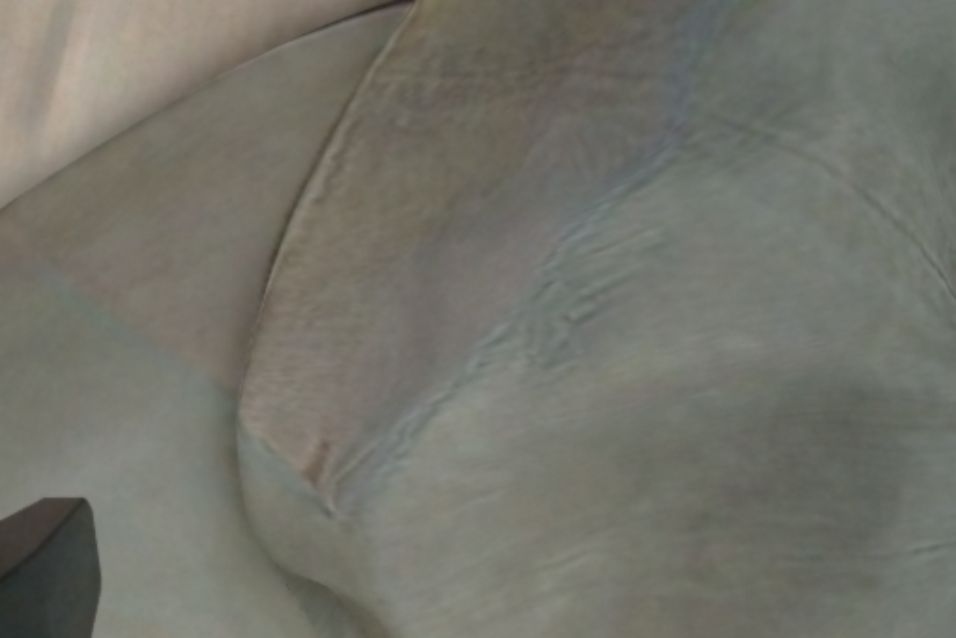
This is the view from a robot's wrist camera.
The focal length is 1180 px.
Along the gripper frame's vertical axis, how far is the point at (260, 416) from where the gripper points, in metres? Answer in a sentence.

The gripper should go 0.019 meters down.

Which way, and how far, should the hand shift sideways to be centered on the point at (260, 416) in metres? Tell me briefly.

0.033 meters to the left, more or less.

